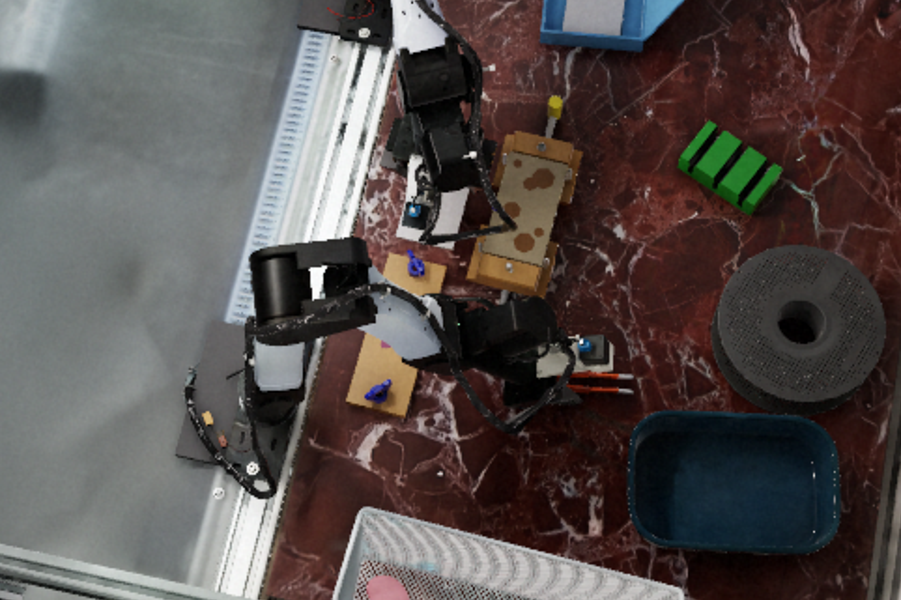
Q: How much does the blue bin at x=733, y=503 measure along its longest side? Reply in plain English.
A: My estimate is 0.25 m.
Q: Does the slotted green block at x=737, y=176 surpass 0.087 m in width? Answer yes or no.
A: No.
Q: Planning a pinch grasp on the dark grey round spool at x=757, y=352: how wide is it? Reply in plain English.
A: roughly 0.20 m
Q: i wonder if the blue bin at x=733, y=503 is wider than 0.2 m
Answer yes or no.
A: No.
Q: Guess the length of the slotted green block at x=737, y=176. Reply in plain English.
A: around 0.12 m
